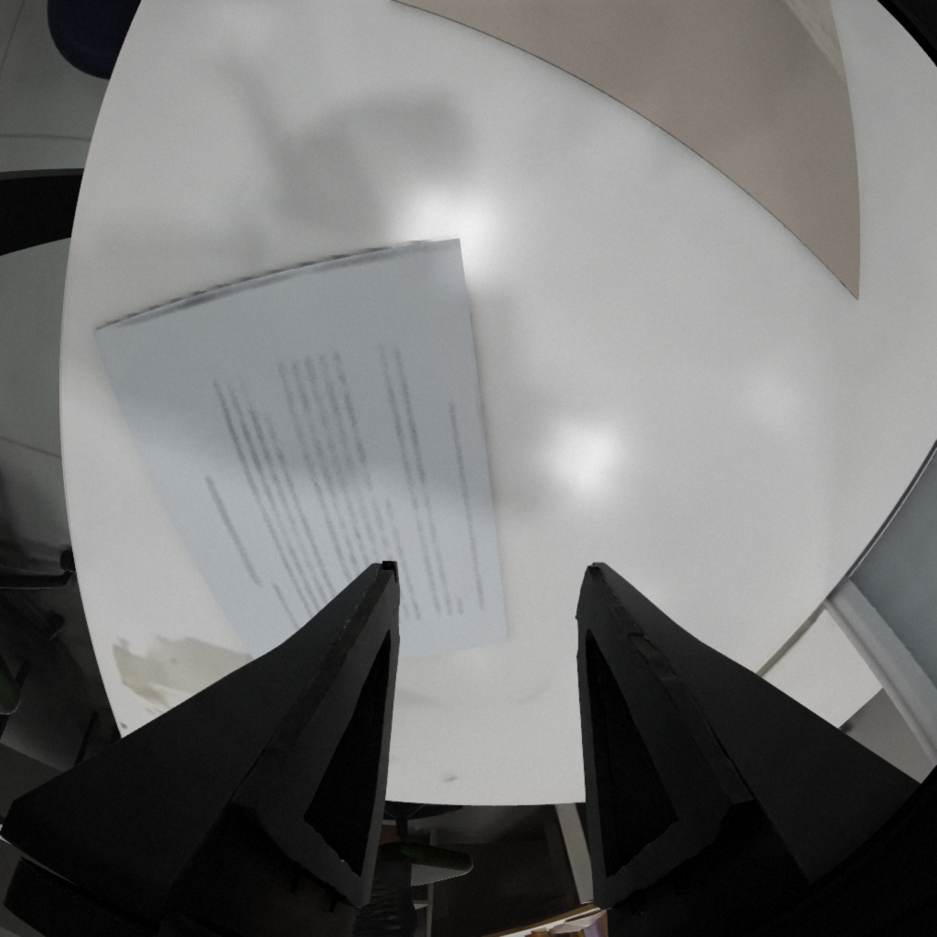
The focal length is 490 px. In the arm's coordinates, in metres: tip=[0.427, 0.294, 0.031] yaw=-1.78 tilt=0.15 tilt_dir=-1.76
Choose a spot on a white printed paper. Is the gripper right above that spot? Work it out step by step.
White printed paper: at (314, 436)
Where the gripper would land: (448, 397)
Error right in the picture: about -0.054 m
Error up in the picture: about -0.014 m
Picture right, in the arm's axes = (cos(yaw), sin(yaw)) = (cos(-1.78), sin(-1.78)) = (-0.208, -0.978)
Picture up, in the arm's axes = (-sin(yaw), cos(yaw)) = (0.978, -0.208)
Move = error right * picture right + error up * picture up = -0.054 * (-0.208, -0.978) + (-0.014) * (0.978, -0.208) = (-0.002, 0.056) m
New position = tip + move = (0.427, 0.294) + (-0.002, 0.056) = (0.425, 0.350) m
Length of the move = sqrt((-0.002)^2 + 0.056^2) = 0.056 m
Lined up (within 0.02 m)? 0.056 >= 0.02, so no
